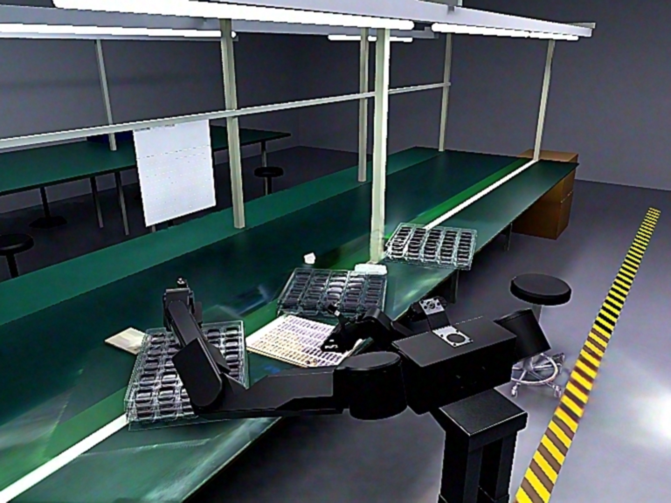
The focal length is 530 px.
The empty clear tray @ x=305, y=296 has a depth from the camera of 192 centimetres.
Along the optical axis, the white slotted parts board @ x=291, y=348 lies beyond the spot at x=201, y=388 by 53 centimetres.
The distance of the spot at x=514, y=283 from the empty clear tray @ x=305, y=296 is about 135 centimetres.
